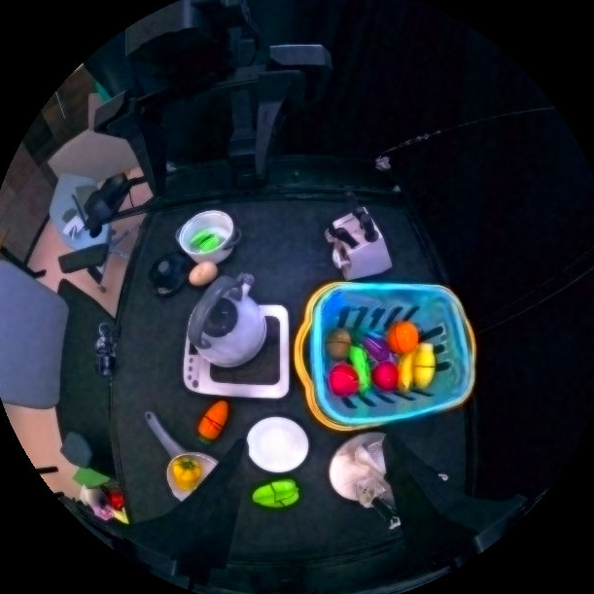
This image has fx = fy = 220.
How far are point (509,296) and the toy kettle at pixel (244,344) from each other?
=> 17.4 inches
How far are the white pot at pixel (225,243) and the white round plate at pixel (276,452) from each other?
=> 15.2 inches
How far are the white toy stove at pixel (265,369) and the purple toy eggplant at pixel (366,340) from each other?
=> 6.9 inches
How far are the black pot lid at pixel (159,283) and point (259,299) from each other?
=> 8.6 inches
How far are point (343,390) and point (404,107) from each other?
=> 28.3 inches
